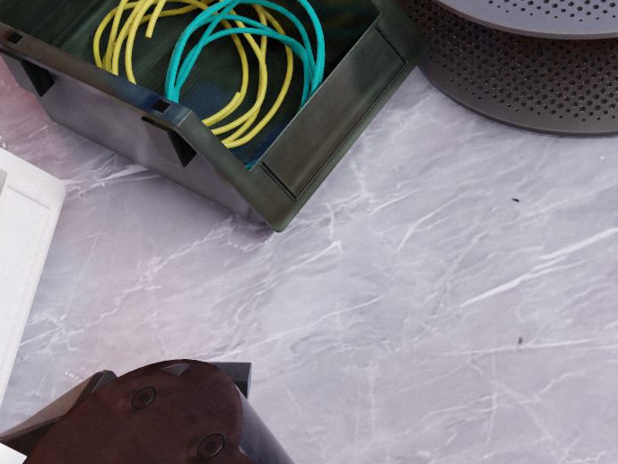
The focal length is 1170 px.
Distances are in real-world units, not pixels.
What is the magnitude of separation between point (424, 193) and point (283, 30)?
122 millimetres

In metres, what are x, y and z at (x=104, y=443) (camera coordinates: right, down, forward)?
(-0.042, 0.043, 0.236)

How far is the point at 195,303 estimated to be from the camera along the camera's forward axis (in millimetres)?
531

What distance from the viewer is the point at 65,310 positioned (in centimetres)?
54.3

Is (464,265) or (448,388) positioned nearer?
(448,388)

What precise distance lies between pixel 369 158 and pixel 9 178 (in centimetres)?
16.8

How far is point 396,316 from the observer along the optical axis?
0.507m

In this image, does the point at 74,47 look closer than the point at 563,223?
No

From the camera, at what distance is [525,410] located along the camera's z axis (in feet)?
1.547

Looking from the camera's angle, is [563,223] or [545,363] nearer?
[545,363]

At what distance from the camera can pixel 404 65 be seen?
0.544 m

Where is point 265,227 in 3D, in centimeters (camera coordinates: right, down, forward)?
(-2.1, -0.2, 54.7)

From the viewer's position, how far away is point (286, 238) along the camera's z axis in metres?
0.542

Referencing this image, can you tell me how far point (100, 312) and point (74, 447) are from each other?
0.992 ft

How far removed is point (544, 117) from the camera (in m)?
0.547

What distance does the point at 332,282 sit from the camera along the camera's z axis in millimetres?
523

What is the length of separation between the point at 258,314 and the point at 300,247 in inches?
1.52
